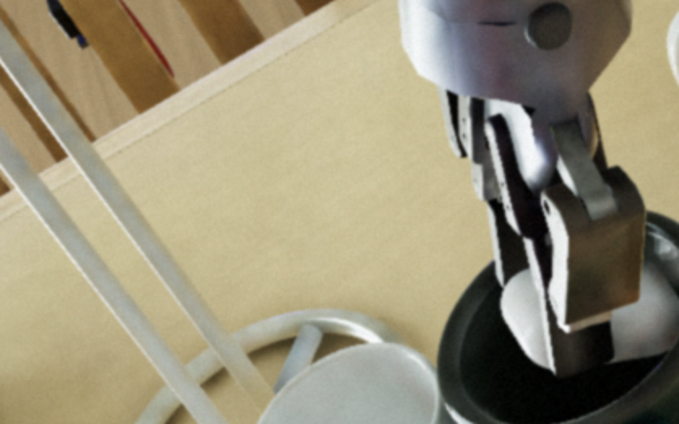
The metal paper towel holder at (x=345, y=320) and the spot at pixel (x=549, y=210) differ in depth, and the closer of them is the spot at pixel (x=549, y=210).
The spot at pixel (x=340, y=419) lies at roughly 4.7 ft from the camera.
Seen from the camera, of the spot at pixel (x=72, y=182) and the spot at pixel (x=280, y=398) the further one is the spot at pixel (x=72, y=182).
Taking depth into account, the spot at pixel (x=463, y=168) and the metal paper towel holder at (x=345, y=320) are 0.3 ft apart.
The z-distance from the camera to the spot at pixel (x=496, y=353) is 4.5 ft.
